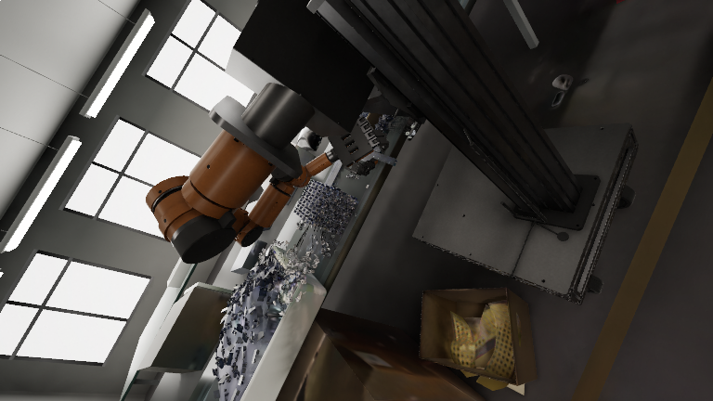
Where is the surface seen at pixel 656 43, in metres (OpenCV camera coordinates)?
(1.316, -0.690, 1.150)

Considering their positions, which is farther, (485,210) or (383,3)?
(485,210)

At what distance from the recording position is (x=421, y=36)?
42.1cm

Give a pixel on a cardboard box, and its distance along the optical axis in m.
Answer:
(438, 342), 1.191 m

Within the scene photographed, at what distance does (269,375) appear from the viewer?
853 millimetres

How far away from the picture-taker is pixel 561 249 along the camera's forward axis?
2.471 ft

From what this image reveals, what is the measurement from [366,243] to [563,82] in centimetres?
156.3

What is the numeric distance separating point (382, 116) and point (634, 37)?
1260 mm

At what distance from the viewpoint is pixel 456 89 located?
488 mm

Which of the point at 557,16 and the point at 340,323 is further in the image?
the point at 557,16

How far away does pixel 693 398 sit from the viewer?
717 millimetres

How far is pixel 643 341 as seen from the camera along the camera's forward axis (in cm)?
82.5

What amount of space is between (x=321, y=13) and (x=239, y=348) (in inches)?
41.88

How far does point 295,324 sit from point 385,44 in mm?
838

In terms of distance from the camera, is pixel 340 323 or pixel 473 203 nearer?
pixel 473 203

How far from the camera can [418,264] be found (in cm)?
161.6

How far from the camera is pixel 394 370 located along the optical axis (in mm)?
936

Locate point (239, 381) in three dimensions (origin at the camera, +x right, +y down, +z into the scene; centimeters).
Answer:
(-38.6, 59.3, 86.2)
